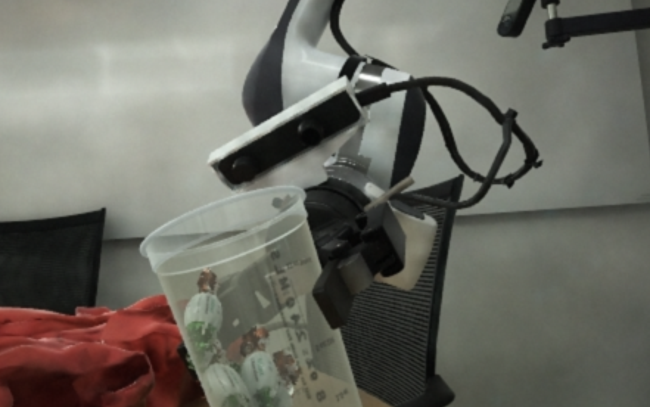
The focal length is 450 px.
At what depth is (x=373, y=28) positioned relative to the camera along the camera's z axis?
49.01 inches

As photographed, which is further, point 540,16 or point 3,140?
point 540,16

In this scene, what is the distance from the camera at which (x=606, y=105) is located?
1283 mm

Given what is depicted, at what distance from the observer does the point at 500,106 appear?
4.144 ft

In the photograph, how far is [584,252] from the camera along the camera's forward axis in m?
1.29

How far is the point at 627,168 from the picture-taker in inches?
50.48

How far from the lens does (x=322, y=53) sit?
426 millimetres

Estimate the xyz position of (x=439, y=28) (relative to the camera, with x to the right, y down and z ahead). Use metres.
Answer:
(0.322, -0.495, 1.257)

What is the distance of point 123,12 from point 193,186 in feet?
1.73

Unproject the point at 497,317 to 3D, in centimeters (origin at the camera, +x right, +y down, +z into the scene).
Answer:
(47.2, 31.1, 127.3)

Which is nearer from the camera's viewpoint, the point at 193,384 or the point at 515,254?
the point at 193,384

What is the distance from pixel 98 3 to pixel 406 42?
0.87 m

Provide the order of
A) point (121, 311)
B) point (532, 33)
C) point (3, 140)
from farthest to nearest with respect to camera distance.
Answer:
point (532, 33) → point (3, 140) → point (121, 311)

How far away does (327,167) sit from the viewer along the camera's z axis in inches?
15.85

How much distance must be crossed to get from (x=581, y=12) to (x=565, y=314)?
853 mm

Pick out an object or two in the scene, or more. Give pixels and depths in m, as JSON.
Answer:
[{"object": "clear cup", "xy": [220, 279], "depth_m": 0.197}]

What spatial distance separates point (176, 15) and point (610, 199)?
1.31m

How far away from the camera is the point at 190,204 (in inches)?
47.26
